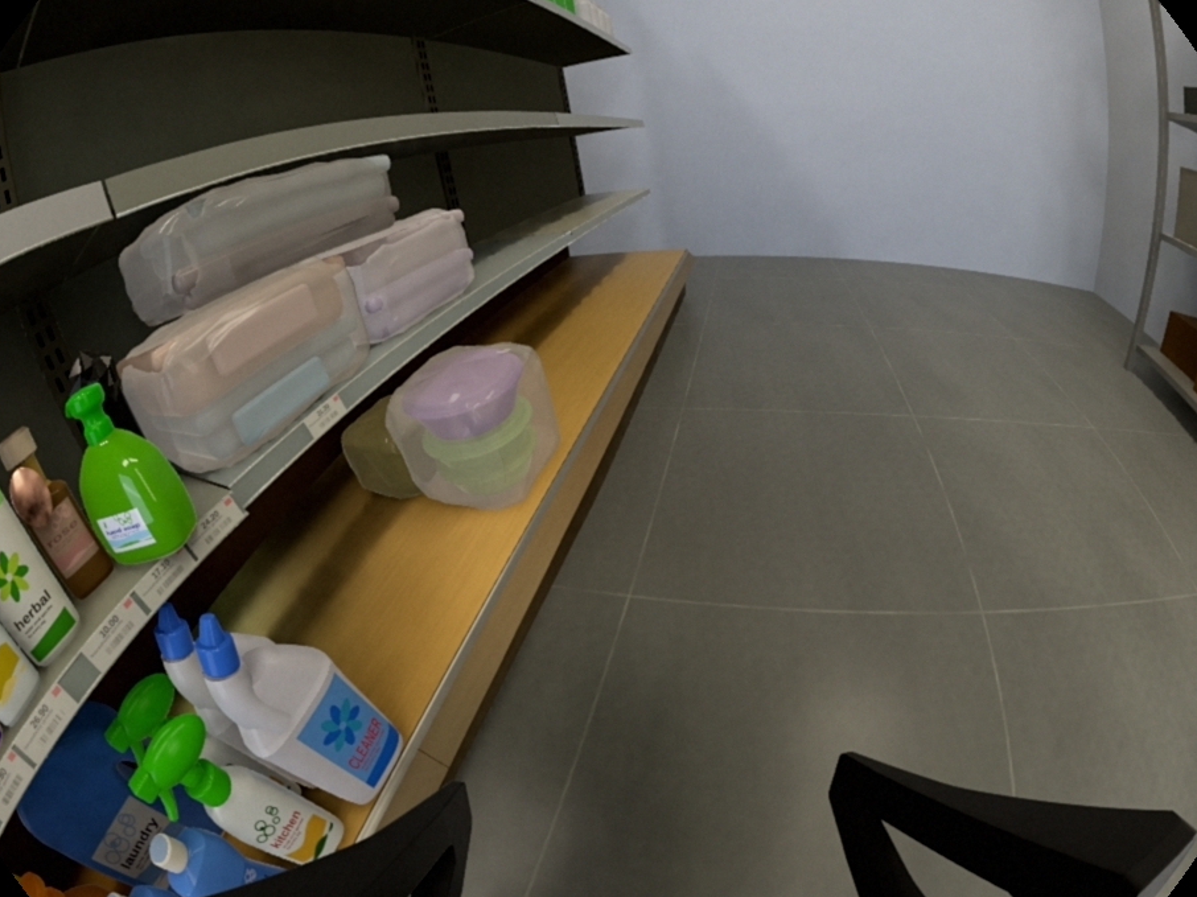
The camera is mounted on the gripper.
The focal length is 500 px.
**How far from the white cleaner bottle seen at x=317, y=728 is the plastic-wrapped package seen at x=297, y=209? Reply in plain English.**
distance from the plastic-wrapped package seen at x=297, y=209 to the white cleaner bottle seen at x=317, y=728 is roughly 0.480 metres

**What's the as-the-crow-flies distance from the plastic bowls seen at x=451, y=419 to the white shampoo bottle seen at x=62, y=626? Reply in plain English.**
The estimated distance from the white shampoo bottle seen at x=62, y=626 to the plastic bowls seen at x=451, y=419 is 0.500 metres.

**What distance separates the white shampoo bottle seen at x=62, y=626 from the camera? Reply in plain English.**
The white shampoo bottle seen at x=62, y=626 appears at a camera distance of 0.187 metres.

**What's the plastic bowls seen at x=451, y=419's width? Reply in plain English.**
The plastic bowls seen at x=451, y=419 is roughly 0.239 metres across.

